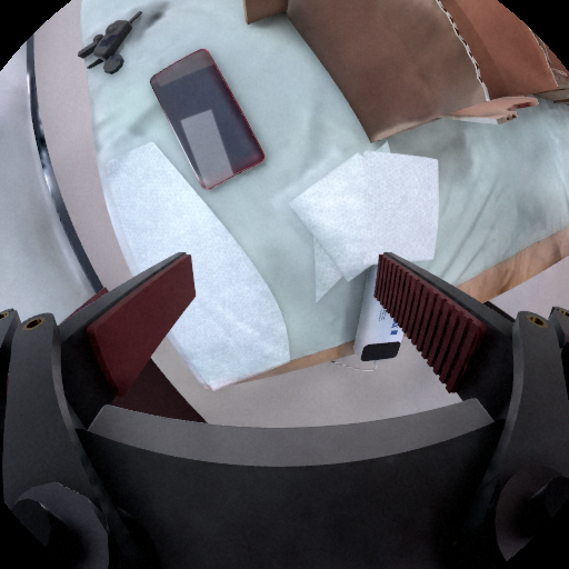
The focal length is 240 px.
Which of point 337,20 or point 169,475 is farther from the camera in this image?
point 337,20

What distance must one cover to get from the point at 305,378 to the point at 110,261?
96.3 cm

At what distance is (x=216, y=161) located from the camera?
23.5 cm

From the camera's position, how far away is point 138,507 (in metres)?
0.013

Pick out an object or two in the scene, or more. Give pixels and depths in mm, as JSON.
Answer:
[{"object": "smartphone", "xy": [191, 108], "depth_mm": 208}, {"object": "white textured sheet", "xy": [400, 215], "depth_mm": 249}, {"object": "black tripod clamp", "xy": [110, 68], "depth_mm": 165}, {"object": "large translucent sheet", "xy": [170, 217], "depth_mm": 256}]

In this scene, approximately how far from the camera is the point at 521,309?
106.2 centimetres

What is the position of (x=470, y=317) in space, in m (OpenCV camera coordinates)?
(0.046, 0.008, 0.048)

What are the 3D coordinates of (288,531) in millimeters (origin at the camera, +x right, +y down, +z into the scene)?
(0, 20, 13)

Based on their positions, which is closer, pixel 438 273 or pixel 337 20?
pixel 337 20

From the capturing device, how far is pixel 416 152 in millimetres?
248

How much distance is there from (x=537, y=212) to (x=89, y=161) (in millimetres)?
1316

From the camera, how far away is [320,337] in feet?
1.117

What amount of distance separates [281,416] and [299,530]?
1321 millimetres

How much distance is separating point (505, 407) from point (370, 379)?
3.976ft

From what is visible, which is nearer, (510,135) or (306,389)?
(510,135)

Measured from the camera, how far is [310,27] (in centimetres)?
15.6

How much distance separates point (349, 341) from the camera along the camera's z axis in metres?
0.350

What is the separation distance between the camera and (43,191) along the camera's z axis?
1.828 ft
